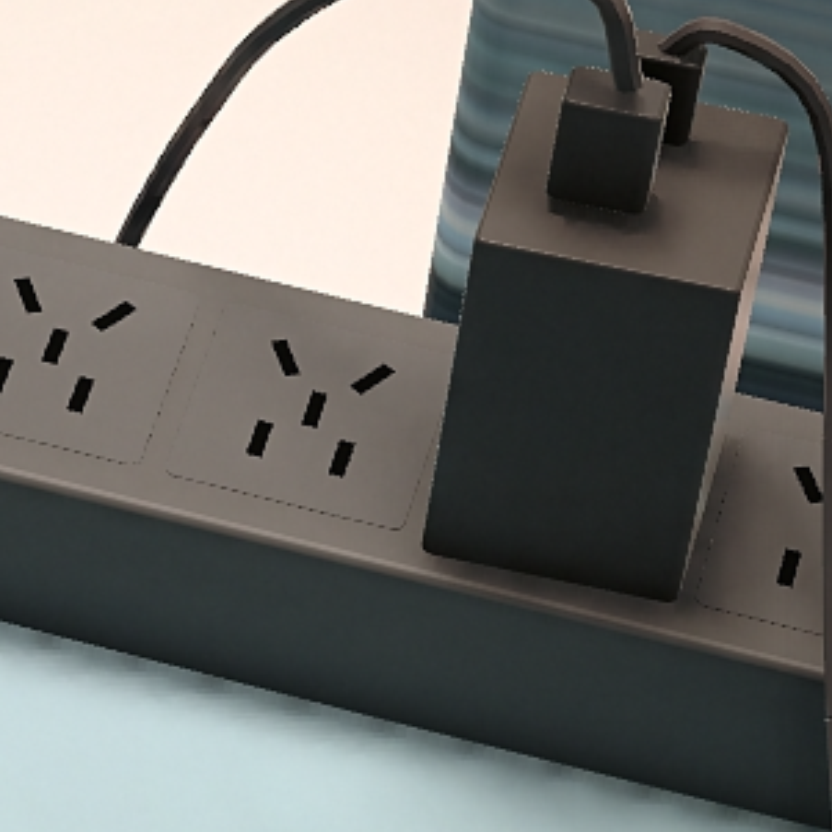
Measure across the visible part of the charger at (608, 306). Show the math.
Physical size: about 4.3 cm
Opposite edges: (467, 277), (746, 336)
Apparent size = sqrt((746 - 467)^2 + (336 - 277)^2) = 285 px
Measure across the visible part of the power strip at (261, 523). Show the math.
Physical size: about 6.3 cm
Opposite edges: (223, 676), (319, 293)
Apparent size = sqrt((319 - 223)^2 + (676 - 293)^2) = 395 px
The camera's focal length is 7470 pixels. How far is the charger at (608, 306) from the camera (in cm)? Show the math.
Distance = focal length * physical size / apparent size = 7470 * 4.3 / 285 = 112.7 cm
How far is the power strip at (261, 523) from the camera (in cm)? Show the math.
Distance = focal length * physical size / apparent size = 7470 * 6.3 / 395 = 119.1 cm
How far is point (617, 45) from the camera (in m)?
1.05
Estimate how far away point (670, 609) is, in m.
1.10
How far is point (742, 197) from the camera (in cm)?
107.2
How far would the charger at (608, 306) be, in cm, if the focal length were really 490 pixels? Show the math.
Distance = focal length * physical size / apparent size = 490 * 4.3 / 285 = 7.4 cm
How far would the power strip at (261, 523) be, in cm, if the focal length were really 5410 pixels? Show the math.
Distance = focal length * physical size / apparent size = 5410 * 6.3 / 395 = 86.3 cm
